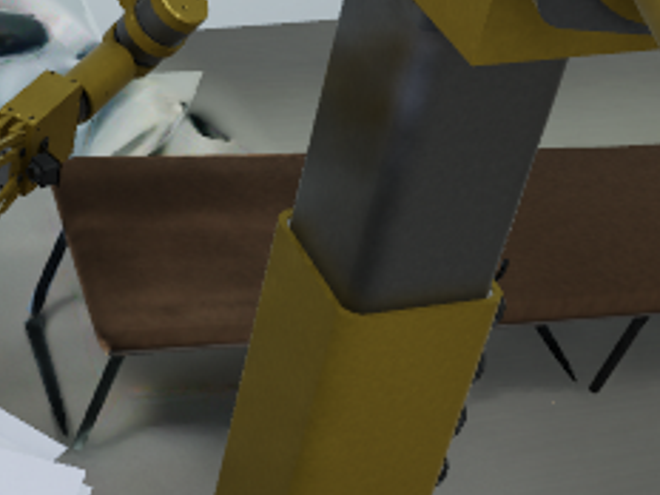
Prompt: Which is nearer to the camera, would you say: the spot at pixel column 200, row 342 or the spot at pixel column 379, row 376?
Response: From the camera's viewpoint, the closer of the spot at pixel column 200, row 342 and the spot at pixel column 379, row 376 is the spot at pixel column 379, row 376.

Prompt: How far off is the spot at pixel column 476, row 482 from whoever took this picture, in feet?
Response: The depth at the spot at pixel column 476, row 482 is 8.1 ft.

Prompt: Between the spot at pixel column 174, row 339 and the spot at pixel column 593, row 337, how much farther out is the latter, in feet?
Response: Relative to the camera, the spot at pixel column 593, row 337 is deeper than the spot at pixel column 174, row 339 by 1.8 ft.

